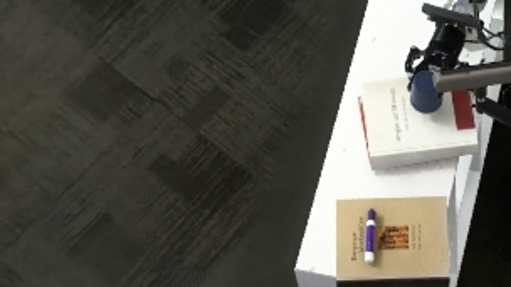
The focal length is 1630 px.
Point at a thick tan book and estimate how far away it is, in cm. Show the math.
Position in the image: (394, 266)
Opposite edges: (336, 246), (448, 243)
Size in pixels = √((448 - 336)² + (246 - 243)²) = 112 px
Physical size ≈ 24.3 cm
Distance = focal length · physical size / size in pixels = 1630 · 24.3 / 112 = 353.7 cm
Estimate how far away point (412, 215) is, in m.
3.535
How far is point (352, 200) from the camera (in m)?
3.556
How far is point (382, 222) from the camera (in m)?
3.529
